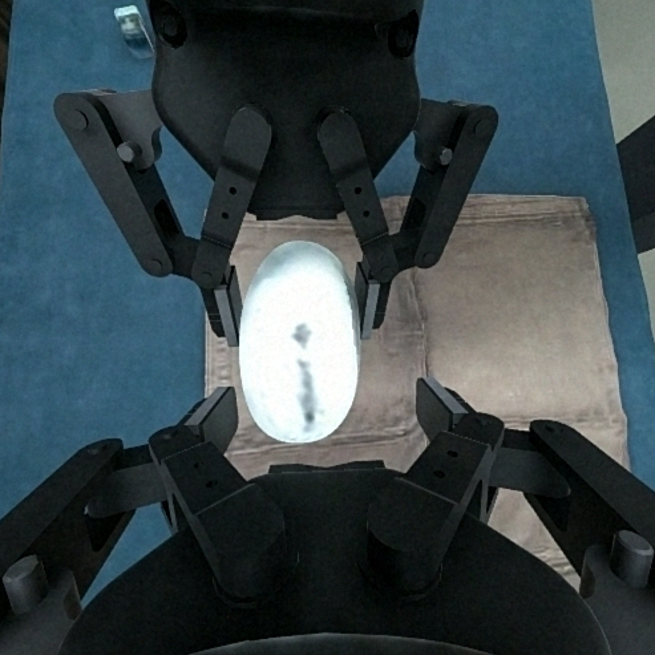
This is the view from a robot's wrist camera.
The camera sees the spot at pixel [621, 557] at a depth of 5 centimeters.
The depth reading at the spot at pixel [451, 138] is 11 centimeters.
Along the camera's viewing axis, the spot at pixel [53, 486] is 7 centimeters out.
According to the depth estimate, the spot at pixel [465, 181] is 11 centimeters from the camera.
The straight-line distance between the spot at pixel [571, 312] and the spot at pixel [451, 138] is 31 centimeters.
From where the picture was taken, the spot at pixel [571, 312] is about 32 centimeters away.
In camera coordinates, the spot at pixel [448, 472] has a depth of 7 centimeters.
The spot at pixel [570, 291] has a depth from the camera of 32 centimeters.
